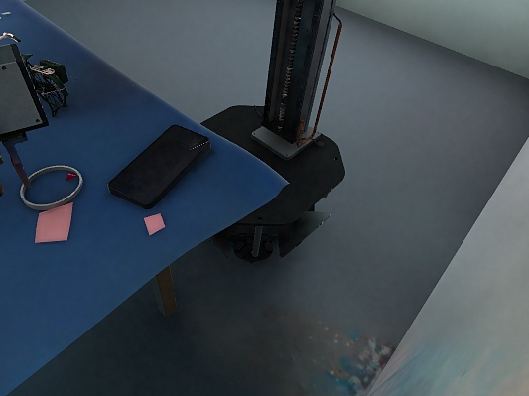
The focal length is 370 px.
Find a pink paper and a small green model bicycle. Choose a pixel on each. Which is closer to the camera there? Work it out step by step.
Pink paper: pixel (55, 229), depth ≈ 47.8 cm
Small green model bicycle: pixel (31, 69), depth ≈ 60.8 cm
Depths: 47.8 < 60.8
Answer: pink paper
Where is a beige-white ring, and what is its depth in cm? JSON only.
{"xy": [59, 167], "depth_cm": 55.5}
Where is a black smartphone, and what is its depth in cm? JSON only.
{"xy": [157, 171], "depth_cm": 54.4}
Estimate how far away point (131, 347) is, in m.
1.136
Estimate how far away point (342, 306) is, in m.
1.255
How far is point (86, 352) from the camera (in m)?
1.121
